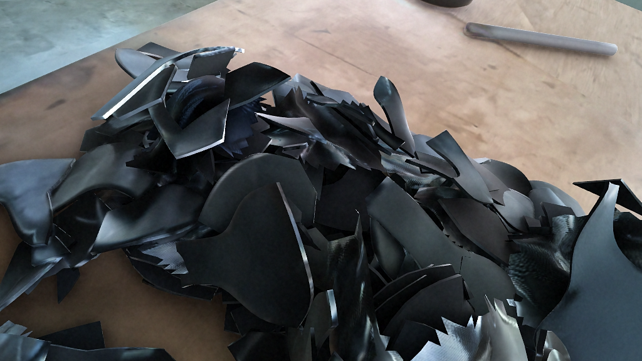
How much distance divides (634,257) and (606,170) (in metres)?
0.215

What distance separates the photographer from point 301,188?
0.602 ft

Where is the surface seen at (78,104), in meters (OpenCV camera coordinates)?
(-0.159, -0.050, 0.293)

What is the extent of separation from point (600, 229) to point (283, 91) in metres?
0.187

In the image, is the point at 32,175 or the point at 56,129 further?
the point at 56,129

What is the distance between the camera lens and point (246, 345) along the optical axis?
171 mm

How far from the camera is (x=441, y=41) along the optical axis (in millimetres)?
469

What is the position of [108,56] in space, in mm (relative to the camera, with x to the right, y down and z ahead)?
(-158, -93, 334)

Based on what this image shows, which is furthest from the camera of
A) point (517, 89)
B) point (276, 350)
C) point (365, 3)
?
point (365, 3)

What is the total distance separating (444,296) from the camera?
14.9 centimetres

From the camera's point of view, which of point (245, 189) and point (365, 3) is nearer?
point (245, 189)

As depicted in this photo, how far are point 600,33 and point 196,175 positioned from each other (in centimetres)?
58.6

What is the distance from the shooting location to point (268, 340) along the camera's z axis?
170 millimetres

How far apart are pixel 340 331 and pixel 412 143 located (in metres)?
0.143

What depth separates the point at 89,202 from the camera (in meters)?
0.213

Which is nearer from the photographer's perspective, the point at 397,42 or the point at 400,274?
the point at 400,274

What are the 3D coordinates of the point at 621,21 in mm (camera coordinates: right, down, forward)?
(423, -224, 632)

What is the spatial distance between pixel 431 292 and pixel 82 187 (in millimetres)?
174

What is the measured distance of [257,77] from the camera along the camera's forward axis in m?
0.195

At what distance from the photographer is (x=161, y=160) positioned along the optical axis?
0.202 meters

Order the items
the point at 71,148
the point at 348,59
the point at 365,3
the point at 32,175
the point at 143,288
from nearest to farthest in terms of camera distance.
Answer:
the point at 143,288 → the point at 32,175 → the point at 71,148 → the point at 348,59 → the point at 365,3

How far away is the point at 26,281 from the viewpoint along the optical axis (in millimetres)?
189

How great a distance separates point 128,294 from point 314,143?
11.6 cm
